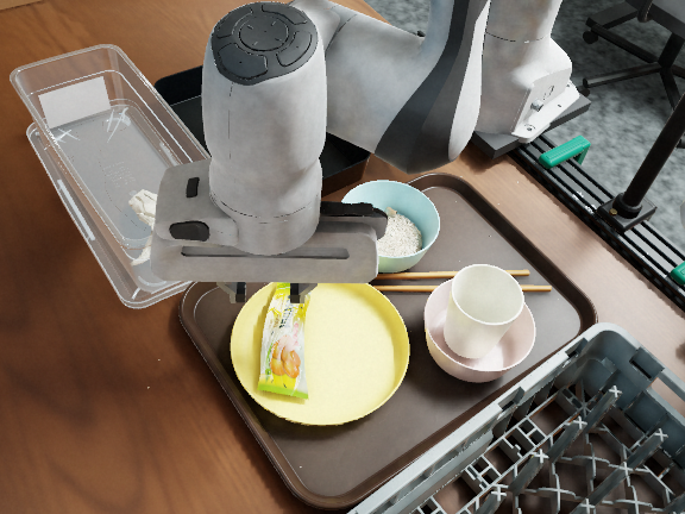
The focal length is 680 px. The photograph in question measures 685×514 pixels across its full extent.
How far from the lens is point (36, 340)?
28.18 inches

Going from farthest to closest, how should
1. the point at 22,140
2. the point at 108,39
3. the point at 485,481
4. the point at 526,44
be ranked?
the point at 108,39
the point at 22,140
the point at 526,44
the point at 485,481

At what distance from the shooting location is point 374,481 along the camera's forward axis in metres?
0.635

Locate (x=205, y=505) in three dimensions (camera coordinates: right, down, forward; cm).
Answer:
(-12.4, 22.5, 62.5)

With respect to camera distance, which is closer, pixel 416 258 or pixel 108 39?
pixel 416 258

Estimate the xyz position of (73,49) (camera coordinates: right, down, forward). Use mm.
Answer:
(-393, -303, 1018)

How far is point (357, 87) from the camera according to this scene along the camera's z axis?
0.496 meters

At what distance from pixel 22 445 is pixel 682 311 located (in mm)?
734

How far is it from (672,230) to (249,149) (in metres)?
1.807

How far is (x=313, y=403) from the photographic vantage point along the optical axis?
0.685 meters

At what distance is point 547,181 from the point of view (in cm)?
90.9

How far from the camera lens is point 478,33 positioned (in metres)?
0.480

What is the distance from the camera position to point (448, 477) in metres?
0.622

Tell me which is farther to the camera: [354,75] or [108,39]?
[108,39]

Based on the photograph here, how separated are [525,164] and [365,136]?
0.484 metres

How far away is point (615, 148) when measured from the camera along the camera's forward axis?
7.069 ft

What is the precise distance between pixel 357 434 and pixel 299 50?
1.281 feet
